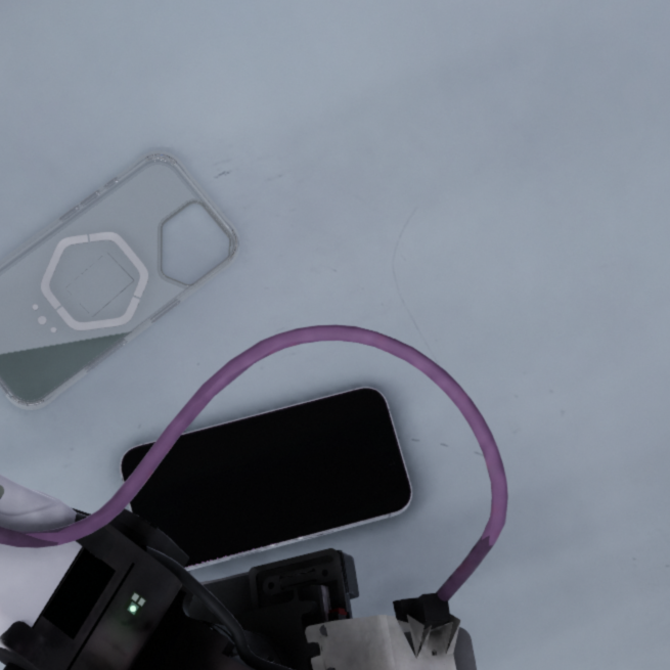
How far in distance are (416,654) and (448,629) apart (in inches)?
0.71

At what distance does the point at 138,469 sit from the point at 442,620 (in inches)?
7.39

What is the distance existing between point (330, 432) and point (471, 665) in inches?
9.92

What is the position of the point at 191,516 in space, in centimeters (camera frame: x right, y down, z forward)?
(-7.5, 9.5, 154.0)

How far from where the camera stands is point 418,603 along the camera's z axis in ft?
4.339

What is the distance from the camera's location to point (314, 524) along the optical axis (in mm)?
1542

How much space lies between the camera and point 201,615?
1.410 meters

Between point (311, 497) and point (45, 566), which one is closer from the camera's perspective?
point (45, 566)

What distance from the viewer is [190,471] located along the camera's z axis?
1546mm

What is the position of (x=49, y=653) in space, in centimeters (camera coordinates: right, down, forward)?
(-11.6, 13.0, 119.3)

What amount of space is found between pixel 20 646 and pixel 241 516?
36.8 cm

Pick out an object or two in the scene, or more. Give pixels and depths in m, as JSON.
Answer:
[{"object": "clear phone case", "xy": [110, 265], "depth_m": 1.574}]

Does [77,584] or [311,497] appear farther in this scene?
[311,497]

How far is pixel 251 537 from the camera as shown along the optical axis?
153.9cm

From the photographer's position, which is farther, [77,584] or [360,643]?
[360,643]

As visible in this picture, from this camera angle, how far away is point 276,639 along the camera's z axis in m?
1.361

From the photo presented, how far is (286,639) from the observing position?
1.359 m

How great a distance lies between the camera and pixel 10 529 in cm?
116.6
